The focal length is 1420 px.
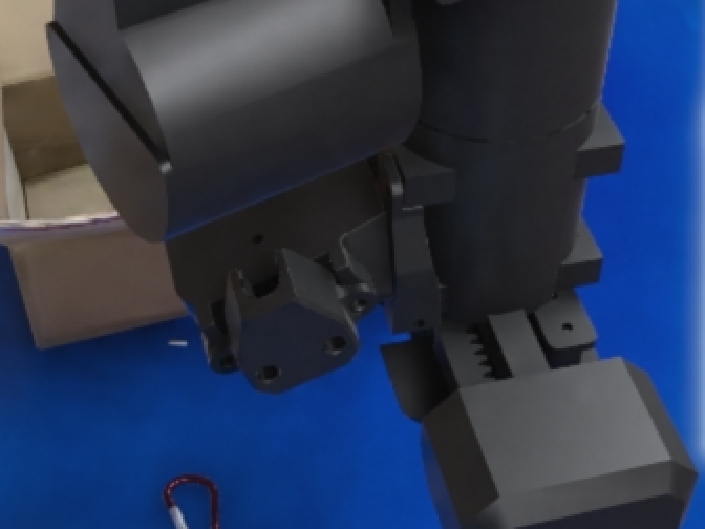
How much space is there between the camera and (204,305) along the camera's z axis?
354 mm

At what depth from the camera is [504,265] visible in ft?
1.19

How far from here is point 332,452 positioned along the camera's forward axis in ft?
1.90

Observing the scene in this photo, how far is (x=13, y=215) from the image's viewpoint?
60.2cm

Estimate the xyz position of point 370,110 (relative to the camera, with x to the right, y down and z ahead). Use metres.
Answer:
(0.004, -0.032, 0.295)

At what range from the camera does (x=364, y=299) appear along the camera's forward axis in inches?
13.87

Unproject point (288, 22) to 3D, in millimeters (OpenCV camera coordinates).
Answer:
(-13, -48, 281)

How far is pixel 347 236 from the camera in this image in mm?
353

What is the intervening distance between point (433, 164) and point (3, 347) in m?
0.33

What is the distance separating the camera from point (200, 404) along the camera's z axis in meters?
0.60

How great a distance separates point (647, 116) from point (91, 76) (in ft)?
1.56

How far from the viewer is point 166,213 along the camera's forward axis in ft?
0.93

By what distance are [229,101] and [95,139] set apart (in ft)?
0.15

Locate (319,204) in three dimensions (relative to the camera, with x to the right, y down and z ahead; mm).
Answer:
(-8, -15, 362)

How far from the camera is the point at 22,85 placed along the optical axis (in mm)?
642
